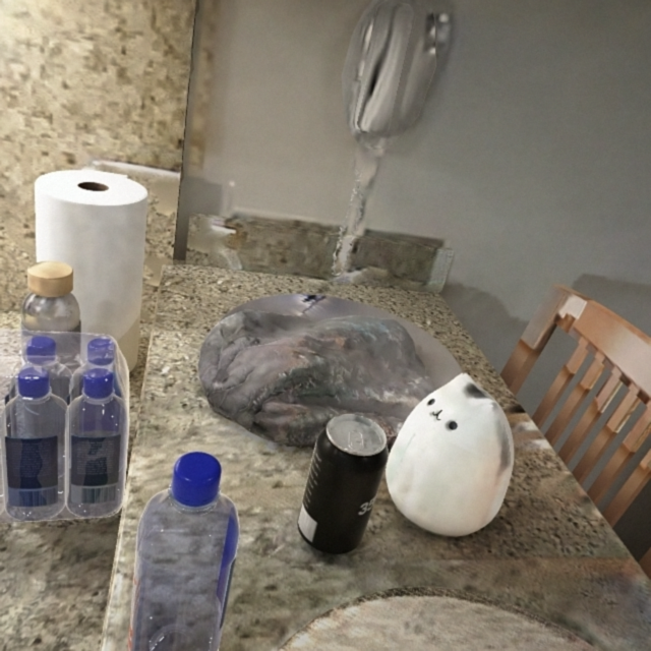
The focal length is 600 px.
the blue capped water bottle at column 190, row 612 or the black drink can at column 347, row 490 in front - The blue capped water bottle.
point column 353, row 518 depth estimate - 53 centimetres.
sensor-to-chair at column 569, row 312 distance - 105 centimetres.
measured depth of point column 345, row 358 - 74 centimetres.
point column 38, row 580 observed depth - 61 centimetres.
